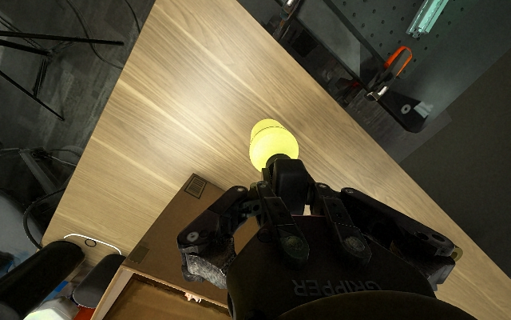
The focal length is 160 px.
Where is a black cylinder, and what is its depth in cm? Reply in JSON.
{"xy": [51, 266], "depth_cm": 43.1}
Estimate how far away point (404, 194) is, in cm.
49.1
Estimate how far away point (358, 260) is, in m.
0.063
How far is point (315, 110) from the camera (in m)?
0.392
